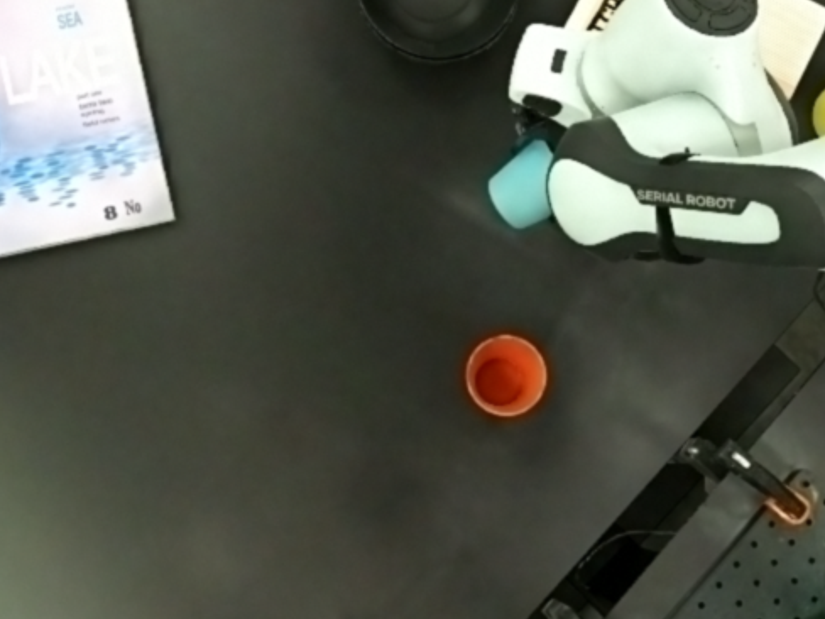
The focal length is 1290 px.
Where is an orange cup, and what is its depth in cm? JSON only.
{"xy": [508, 381], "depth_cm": 132.8}
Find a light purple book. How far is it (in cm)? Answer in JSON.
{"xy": [73, 92], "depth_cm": 134.2}
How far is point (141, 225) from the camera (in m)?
1.33
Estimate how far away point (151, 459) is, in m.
1.31
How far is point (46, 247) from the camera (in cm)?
133.6
